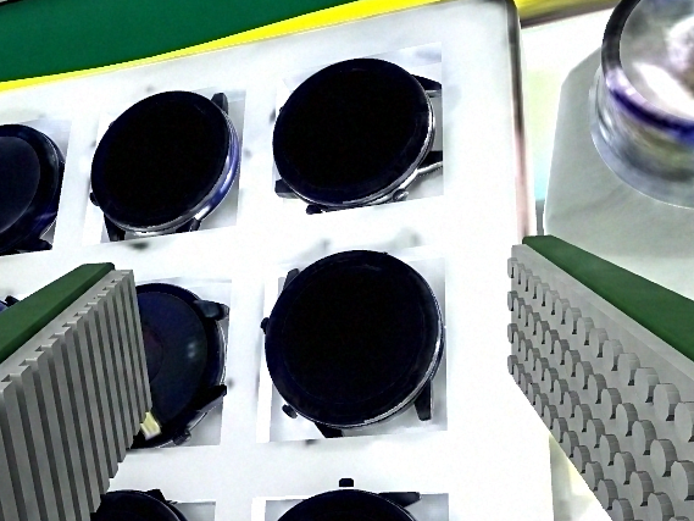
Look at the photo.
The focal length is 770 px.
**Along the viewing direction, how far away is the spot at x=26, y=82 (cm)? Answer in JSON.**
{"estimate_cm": 36.9}

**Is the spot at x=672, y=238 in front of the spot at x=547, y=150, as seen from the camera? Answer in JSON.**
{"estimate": true}

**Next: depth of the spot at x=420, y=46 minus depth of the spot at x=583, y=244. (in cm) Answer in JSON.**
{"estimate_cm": 7.6}

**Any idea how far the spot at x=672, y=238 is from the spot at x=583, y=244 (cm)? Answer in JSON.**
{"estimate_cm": 1.8}

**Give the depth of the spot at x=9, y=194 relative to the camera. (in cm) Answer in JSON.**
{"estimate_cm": 26.6}

